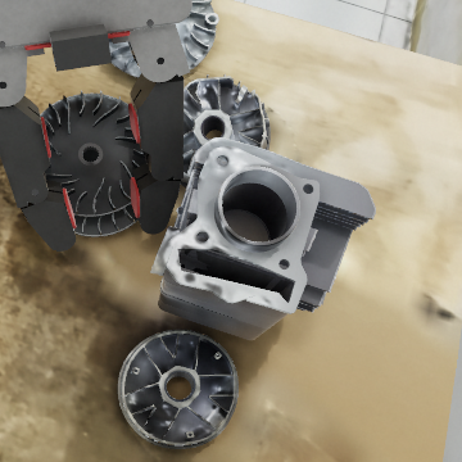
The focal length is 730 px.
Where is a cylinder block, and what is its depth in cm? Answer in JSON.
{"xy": [241, 327], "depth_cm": 60.9}
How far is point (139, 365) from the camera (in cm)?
65.0
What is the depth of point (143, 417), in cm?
63.8
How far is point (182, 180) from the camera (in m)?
0.703
